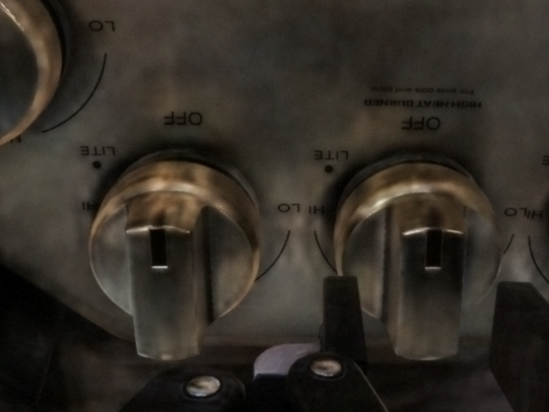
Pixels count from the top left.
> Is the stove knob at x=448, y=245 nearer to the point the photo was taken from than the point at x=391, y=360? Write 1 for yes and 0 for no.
1
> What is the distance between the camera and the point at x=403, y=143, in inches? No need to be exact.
About 8 inches.
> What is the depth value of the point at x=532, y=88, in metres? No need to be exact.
About 0.20 metres.
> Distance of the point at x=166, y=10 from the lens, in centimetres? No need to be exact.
About 19 centimetres.
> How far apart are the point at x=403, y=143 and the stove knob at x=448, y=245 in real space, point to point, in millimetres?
About 40 millimetres.
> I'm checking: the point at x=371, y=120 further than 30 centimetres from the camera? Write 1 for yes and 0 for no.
0
